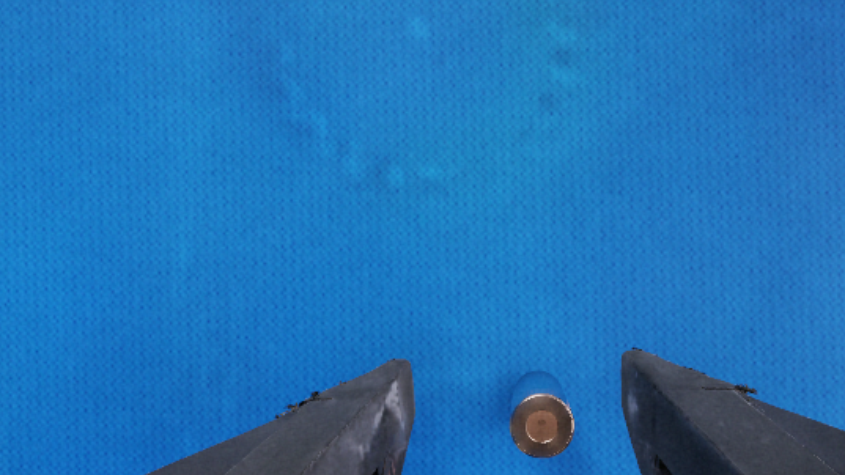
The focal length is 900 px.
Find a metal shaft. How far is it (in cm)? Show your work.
Location: (538, 416)
Edges: (510, 415), (572, 415)
Span in the image = 572 − 510 = 62 px
Physical span ≈ 1.1 cm
Distance from the camera = focal length × physical span / span in the image = 900 × 1.1 / 62 = 16.0 cm
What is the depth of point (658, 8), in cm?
21.6
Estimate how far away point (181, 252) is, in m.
0.218
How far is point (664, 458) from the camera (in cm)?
13.3
